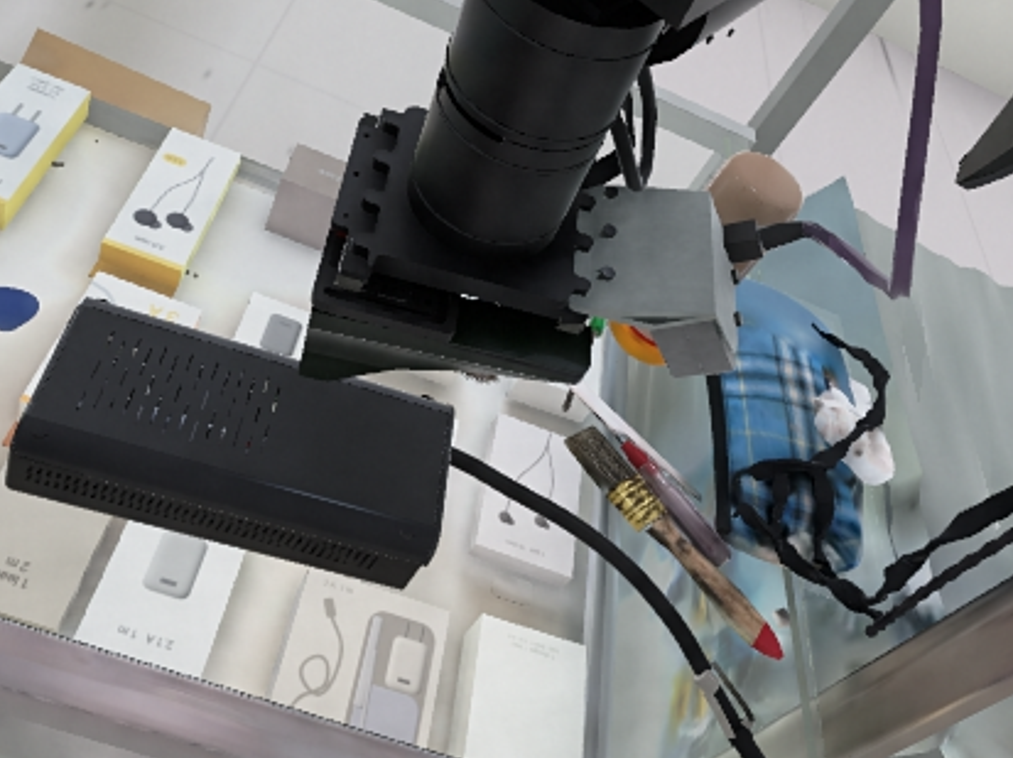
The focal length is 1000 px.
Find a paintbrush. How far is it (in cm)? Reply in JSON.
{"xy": [599, 452], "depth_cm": 56.3}
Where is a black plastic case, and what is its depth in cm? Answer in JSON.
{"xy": [337, 477], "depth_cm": 43.9}
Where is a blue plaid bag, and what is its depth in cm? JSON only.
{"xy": [783, 499], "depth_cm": 53.6}
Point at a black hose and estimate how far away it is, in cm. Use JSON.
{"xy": [705, 678], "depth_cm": 48.1}
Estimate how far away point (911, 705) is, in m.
0.49
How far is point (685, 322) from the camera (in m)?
0.34
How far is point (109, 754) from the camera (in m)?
0.41
